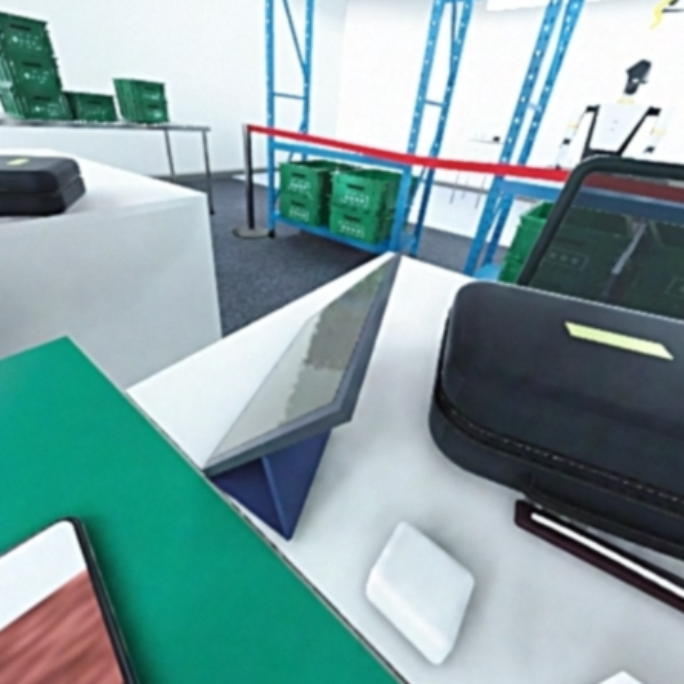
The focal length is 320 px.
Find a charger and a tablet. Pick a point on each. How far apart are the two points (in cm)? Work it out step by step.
Charger: pixel (424, 606), depth ≈ 16.2 cm
Tablet: pixel (296, 390), depth ≈ 21.3 cm
Gap in the image plane ≈ 11.8 cm
Depth gap = 21.3 - 16.2 = 5.1 cm
Straight-line distance = sqrt(gap in the image plane^2 + depth gap^2) = sqrt(11.8^2 + 5.1^2) = 12.9 cm
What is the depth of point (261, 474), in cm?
24.0
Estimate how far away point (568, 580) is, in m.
0.200
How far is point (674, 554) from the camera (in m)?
0.195
